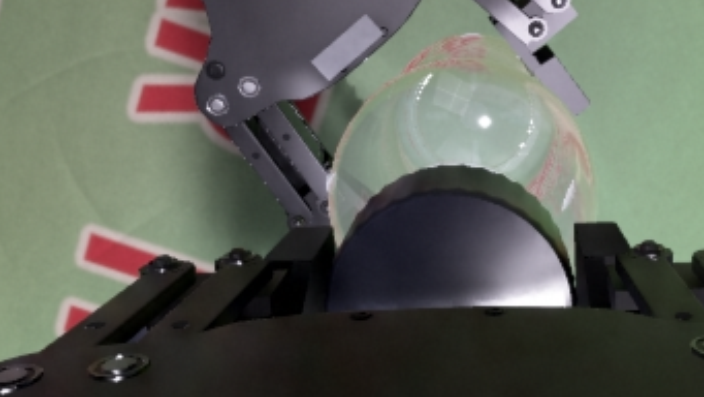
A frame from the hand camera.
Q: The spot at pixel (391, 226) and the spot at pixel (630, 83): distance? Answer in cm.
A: 23.9 cm
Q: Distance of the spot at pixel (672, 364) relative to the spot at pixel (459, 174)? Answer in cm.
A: 6.9 cm
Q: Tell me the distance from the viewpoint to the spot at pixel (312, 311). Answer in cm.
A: 14.7 cm
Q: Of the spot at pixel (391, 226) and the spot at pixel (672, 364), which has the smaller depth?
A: The spot at pixel (672, 364)
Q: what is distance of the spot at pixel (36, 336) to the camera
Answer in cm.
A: 41.7 cm
